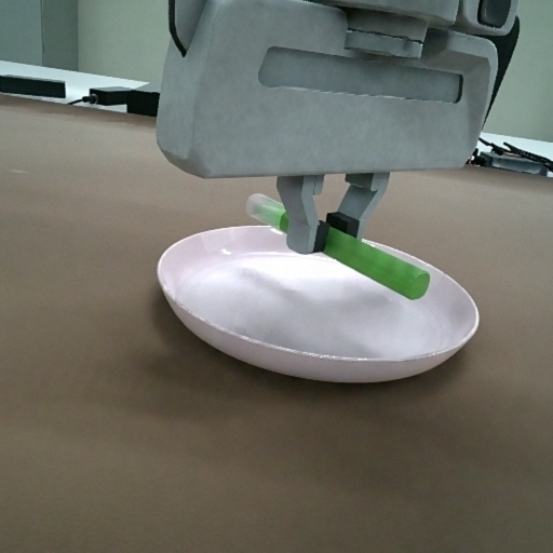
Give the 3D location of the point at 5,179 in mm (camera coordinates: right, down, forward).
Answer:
(-249, -89, 502)

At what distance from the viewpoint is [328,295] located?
342 mm

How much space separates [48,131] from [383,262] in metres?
0.625

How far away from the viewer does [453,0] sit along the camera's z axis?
0.792 feet

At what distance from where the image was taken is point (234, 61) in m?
0.214

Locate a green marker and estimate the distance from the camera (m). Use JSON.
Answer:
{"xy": [366, 255], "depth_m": 0.279}

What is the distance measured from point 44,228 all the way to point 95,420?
0.754 ft

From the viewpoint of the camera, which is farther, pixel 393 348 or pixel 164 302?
pixel 164 302

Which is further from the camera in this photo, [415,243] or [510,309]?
[415,243]

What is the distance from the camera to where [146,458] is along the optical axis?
0.198 metres

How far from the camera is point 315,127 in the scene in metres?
0.252

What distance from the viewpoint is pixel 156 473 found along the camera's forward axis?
0.629 ft

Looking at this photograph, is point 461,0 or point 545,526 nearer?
point 545,526

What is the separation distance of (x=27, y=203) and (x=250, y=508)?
356mm

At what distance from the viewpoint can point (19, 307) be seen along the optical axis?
0.288 meters

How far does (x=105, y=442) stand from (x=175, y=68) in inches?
5.90

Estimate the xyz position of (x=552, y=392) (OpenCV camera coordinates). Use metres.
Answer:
(0.141, 0.059, 0.278)

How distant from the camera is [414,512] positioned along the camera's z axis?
0.191 meters
